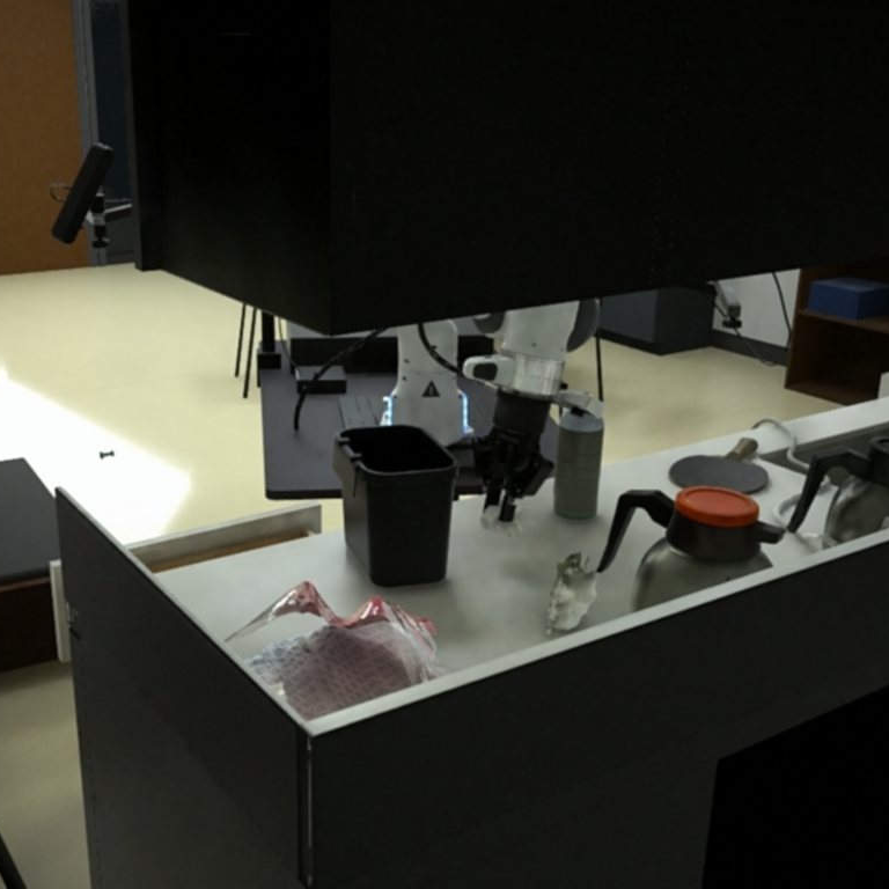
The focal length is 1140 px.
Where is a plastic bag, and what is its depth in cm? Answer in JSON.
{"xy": [420, 663], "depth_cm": 110.4}
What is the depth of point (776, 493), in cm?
179.6
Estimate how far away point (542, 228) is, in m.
0.872
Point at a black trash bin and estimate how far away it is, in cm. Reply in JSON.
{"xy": [394, 543], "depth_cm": 145.2}
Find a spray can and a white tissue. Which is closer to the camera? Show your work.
Spray can: at (580, 474), depth ≈ 166.5 cm
White tissue: at (568, 600), depth ≈ 136.2 cm
Depths: 136.2 < 166.5
Closer to the camera: white tissue
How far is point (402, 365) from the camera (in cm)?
215.2
